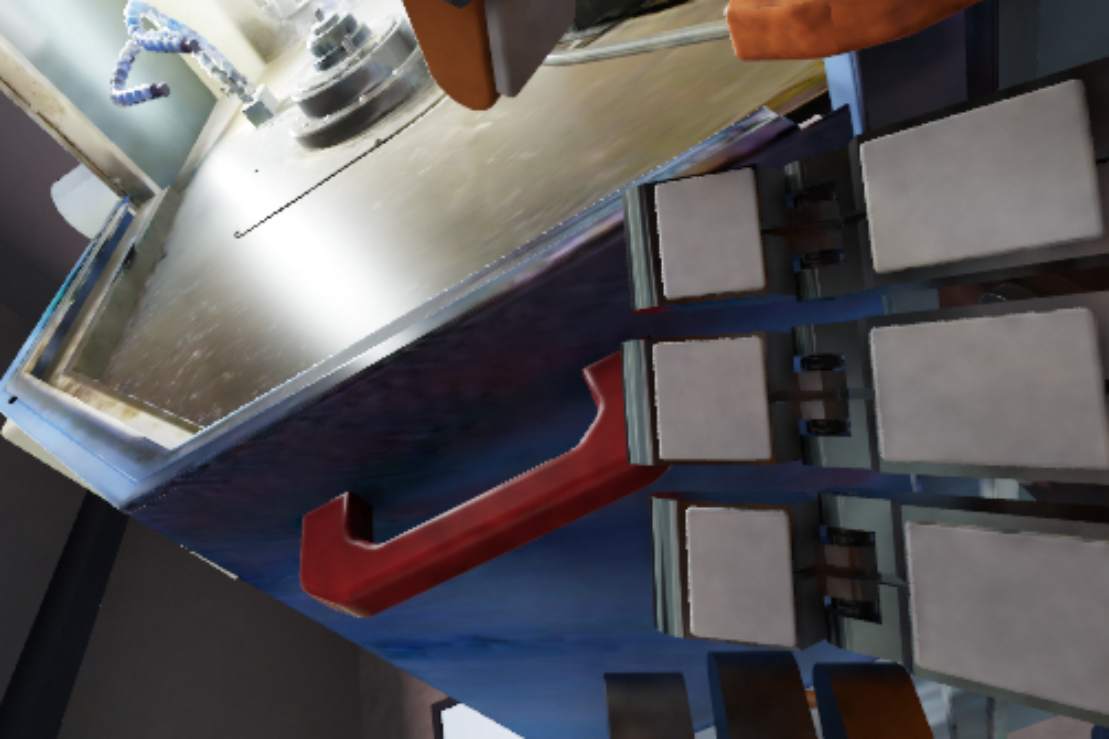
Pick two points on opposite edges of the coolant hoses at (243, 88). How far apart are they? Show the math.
Real size ≈ 9.9 cm
Opposite edges: (220, 64), (270, 118)
Apparent size = sqrt((270 - 220)^2 + (118 - 64)^2) = 74 px
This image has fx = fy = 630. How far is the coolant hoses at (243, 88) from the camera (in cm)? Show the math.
Depth = focal length * real size / apparent size = 630 * 9.9 / 74 = 84.3 cm
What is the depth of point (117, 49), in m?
0.980
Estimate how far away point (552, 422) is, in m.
0.297
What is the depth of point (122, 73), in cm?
77.8
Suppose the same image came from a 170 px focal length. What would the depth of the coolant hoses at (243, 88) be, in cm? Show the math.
Depth = focal length * real size / apparent size = 170 * 9.9 / 74 = 22.7 cm
